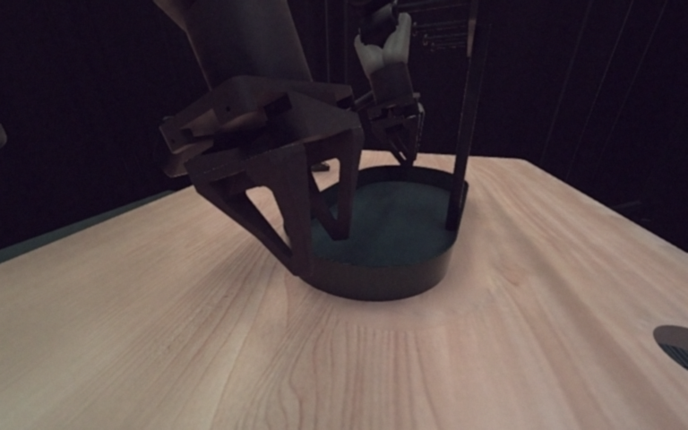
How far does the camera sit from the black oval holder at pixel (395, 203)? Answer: ~348 millimeters
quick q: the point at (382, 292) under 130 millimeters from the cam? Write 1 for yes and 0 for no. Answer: 0
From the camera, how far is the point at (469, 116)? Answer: ~231 millimeters
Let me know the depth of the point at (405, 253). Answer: ~238 millimeters
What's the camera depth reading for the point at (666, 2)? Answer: ~1020 millimeters
